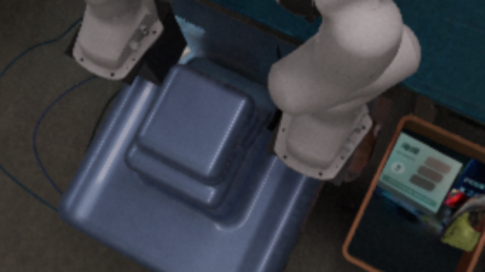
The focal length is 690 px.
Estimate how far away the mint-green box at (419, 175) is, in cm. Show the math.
Physical size: about 16.8 cm
Endpoints: (388, 159), (448, 191)
Apparent size = sqrt((448 - 388)^2 + (191 - 159)^2) = 68 px
Distance = focal length * physical size / apparent size = 690 * 16.8 / 68 = 170.5 cm
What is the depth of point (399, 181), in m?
1.78
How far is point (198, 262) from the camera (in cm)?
175.6
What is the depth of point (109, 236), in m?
1.80
